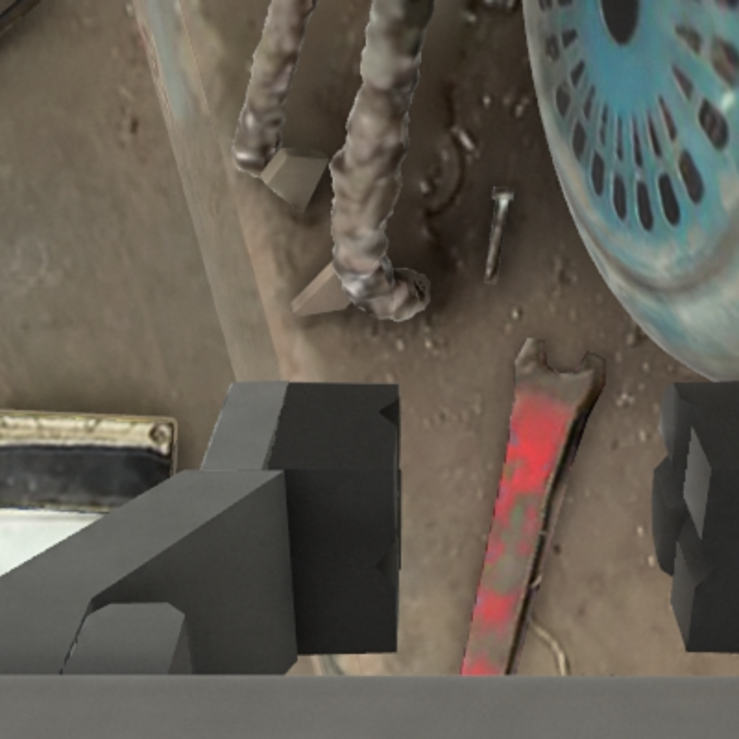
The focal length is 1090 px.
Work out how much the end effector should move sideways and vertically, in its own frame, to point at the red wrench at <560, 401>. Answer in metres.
0.041 m to the right, 0.146 m down
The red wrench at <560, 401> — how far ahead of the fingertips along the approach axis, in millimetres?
277 mm
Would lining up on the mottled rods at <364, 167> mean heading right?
No
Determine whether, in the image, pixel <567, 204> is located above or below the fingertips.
Above
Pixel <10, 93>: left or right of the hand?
Left
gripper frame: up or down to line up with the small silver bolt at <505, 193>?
Down
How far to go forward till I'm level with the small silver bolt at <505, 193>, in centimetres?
30.4 cm
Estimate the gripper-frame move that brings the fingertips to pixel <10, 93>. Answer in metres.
0.173 m to the left, 0.043 m down, 0.340 m forward
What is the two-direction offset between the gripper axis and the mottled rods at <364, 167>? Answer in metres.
0.029 m to the left, 0.044 m down
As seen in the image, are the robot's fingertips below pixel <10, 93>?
Yes
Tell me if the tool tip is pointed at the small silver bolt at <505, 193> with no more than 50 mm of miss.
No
